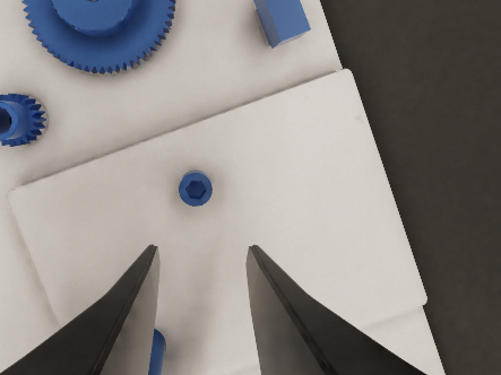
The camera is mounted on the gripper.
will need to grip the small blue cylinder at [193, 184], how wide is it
0.013 metres.
